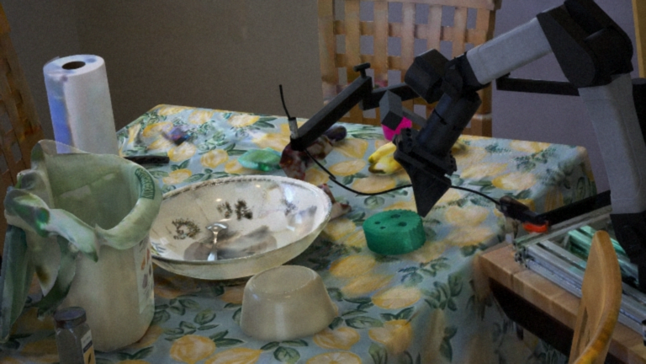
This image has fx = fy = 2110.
Question: Ignore everything else; how wide is the green cylinder? Answer in a sentence.
Answer: That'd be about 9 centimeters.

Question: Teleop here, how wide is the bowl near (298, 301) so I can set the jaws? Tell me briefly.
Answer: Something like 14 centimeters.

Question: Please compare the wooden chair near (601, 270) and the green cylinder and say which is nearer to the camera. Answer in a sentence.
Answer: The wooden chair is the nearer one.

